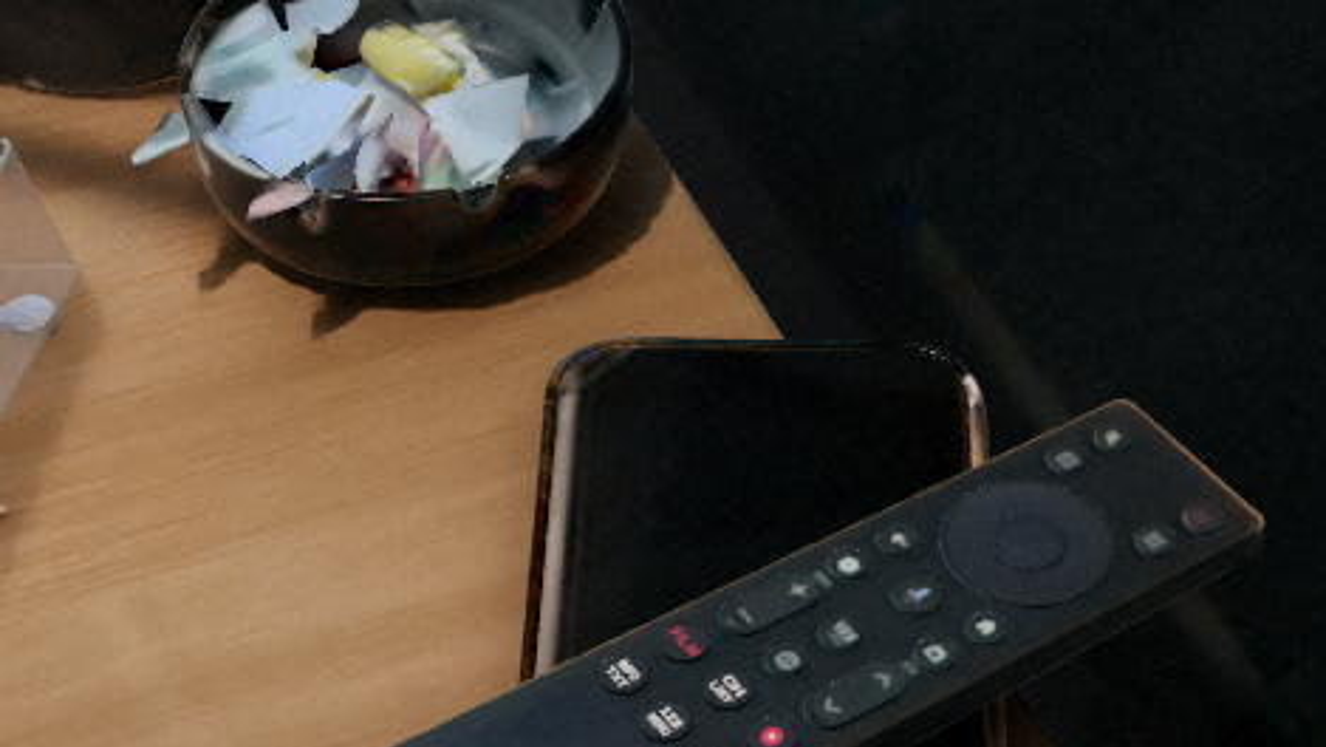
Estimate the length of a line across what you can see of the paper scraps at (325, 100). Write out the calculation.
True size ≈ 5.8 cm
Edges: (223, 116), (494, 76)
Size in the image = √((494 - 223)² + (116 - 76)²) = 274 px
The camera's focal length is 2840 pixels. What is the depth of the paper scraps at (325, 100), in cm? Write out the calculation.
Distance = focal length × true size / size in the image = 2840 × 5.8 / 274 = 60.1 cm
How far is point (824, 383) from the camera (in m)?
0.544
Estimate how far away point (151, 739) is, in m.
0.495
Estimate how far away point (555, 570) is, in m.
0.510
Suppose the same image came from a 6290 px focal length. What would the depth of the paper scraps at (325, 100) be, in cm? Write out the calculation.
Distance = focal length × true size / size in the image = 6290 × 5.8 / 274 = 133.1 cm
